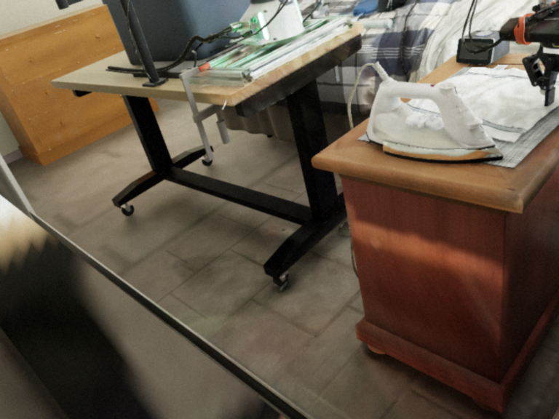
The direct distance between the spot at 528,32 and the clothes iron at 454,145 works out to 21 centimetres.
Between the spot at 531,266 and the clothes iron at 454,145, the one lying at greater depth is the spot at 531,266.
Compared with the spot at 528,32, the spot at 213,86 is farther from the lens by 50 centimetres.
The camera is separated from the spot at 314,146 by 150 centimetres.
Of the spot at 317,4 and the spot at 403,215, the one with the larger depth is the spot at 317,4.
